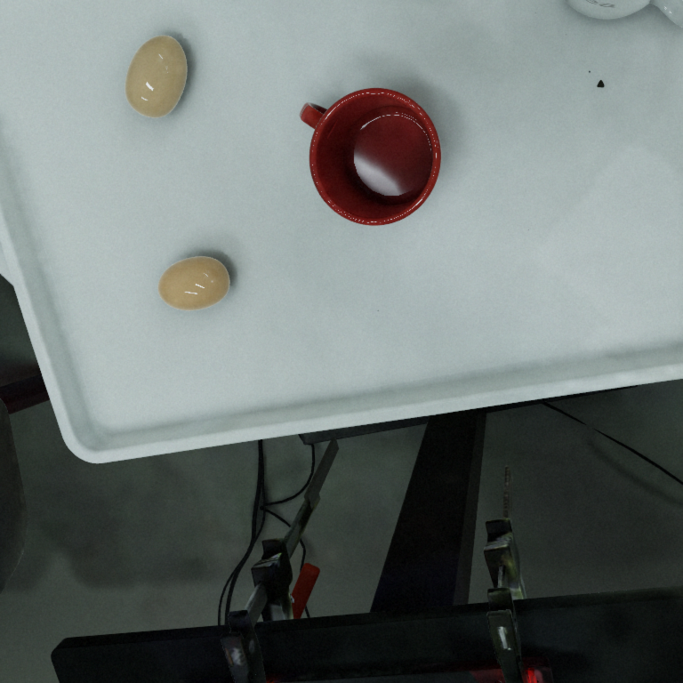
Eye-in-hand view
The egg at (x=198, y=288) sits 605mm from the camera.
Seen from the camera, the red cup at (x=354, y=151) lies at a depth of 589mm.
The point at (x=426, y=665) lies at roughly 564mm from the camera.
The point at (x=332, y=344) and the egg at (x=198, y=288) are 123mm apart.
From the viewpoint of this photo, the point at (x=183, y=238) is 643mm away.
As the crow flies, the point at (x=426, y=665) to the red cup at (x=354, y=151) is 403mm.
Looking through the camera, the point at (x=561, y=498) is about 1399mm away.
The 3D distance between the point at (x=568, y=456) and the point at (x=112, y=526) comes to 990mm.
